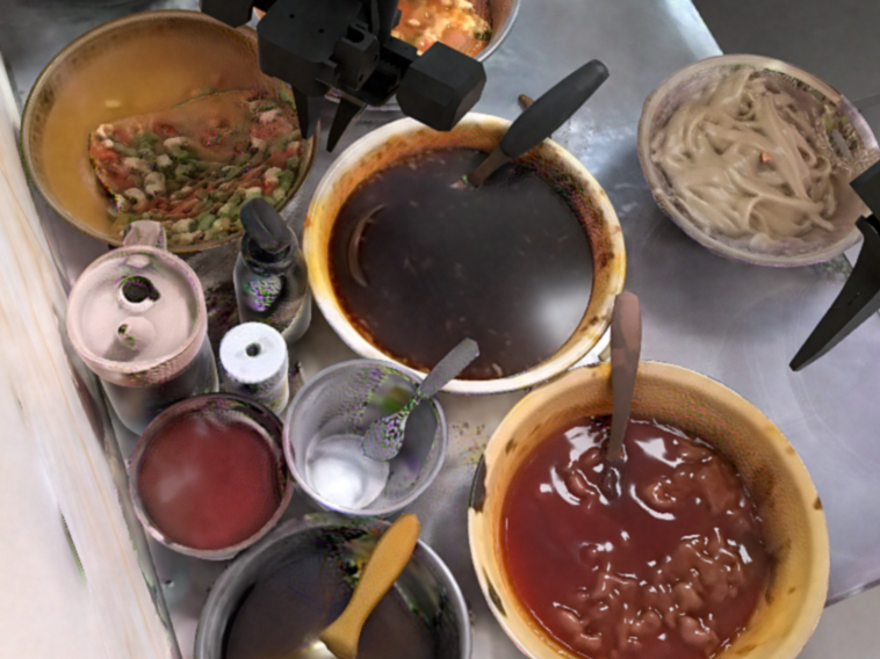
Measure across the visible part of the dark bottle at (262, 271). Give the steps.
Actual size ≈ 5.0 cm
Edge pixels: (233, 274), (307, 267)
Apparent size = √((307 − 233)² + (274 − 267)²) = 74 px
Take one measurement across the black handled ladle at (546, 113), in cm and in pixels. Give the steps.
Actual size ≈ 13.2 cm
Edge pixels: (469, 182), (604, 63)
Apparent size = √((604 − 469)² + (182 − 63)²) = 180 px
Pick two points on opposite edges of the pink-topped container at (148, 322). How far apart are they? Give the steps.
Actual size ≈ 8.1 cm
Edge pixels: (85, 364), (202, 288)
Apparent size = √((202 − 85)² + (364 − 288)²) = 140 px
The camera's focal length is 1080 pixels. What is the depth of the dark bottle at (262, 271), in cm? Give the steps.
Distance = focal length × actual size / apparent size = 1080 × 5.0 / 74 = 73.0 cm
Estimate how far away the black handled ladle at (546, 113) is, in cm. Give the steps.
Distance = focal length × actual size / apparent size = 1080 × 13.2 / 180 = 79.2 cm
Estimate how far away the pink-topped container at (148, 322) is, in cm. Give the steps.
Distance = focal length × actual size / apparent size = 1080 × 8.1 / 140 = 62.5 cm
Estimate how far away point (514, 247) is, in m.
0.80
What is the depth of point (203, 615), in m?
0.65
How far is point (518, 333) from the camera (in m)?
0.77
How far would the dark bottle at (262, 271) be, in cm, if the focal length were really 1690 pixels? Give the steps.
Distance = focal length × actual size / apparent size = 1690 × 5.0 / 74 = 114.2 cm
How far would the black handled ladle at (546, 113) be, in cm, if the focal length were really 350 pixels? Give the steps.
Distance = focal length × actual size / apparent size = 350 × 13.2 / 180 = 25.7 cm
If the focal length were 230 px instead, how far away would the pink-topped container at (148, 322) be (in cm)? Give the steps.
Distance = focal length × actual size / apparent size = 230 × 8.1 / 140 = 13.3 cm
